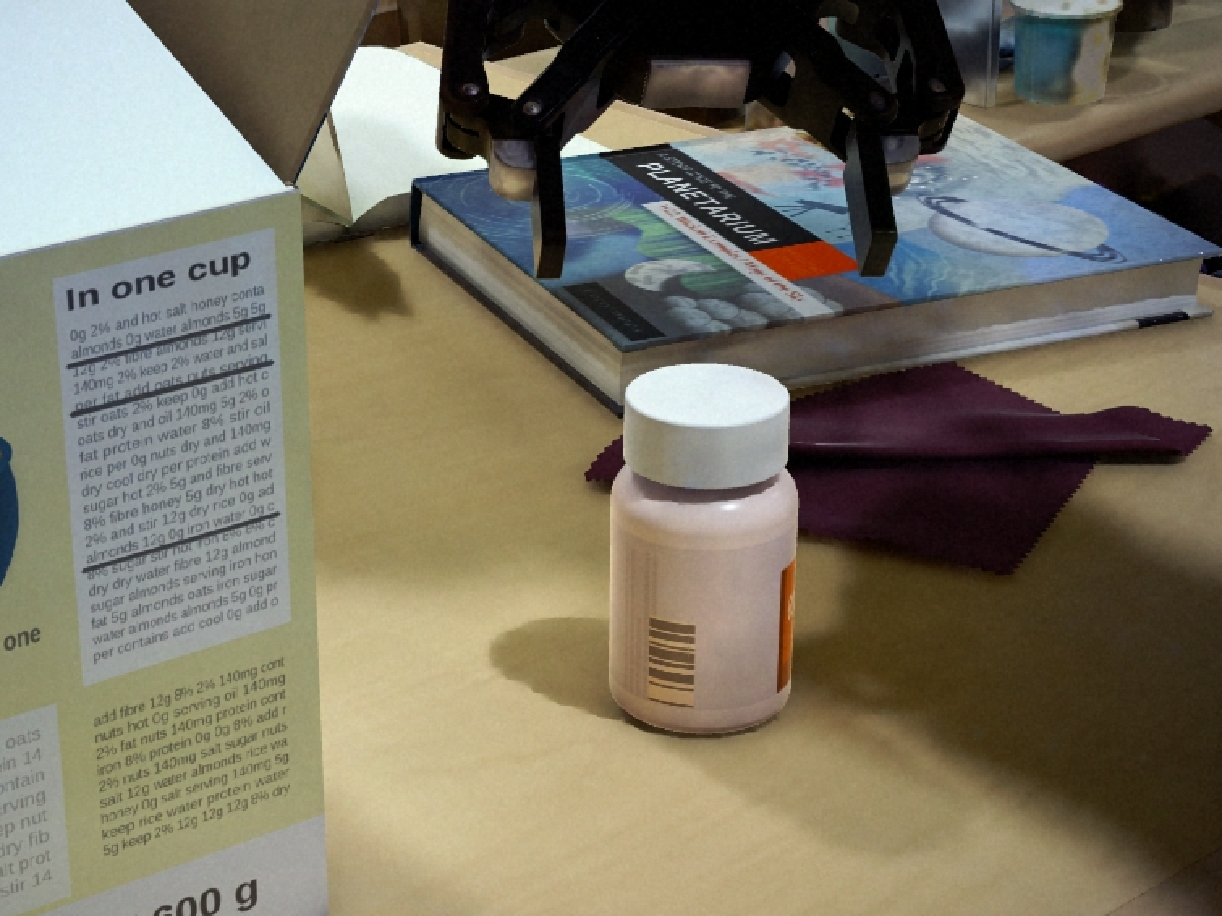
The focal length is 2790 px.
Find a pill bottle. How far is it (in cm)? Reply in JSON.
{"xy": [690, 578], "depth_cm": 73.9}
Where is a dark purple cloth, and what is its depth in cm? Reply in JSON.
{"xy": [973, 465], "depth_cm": 91.8}
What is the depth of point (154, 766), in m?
0.634
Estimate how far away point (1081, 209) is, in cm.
106.5
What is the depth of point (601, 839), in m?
0.712
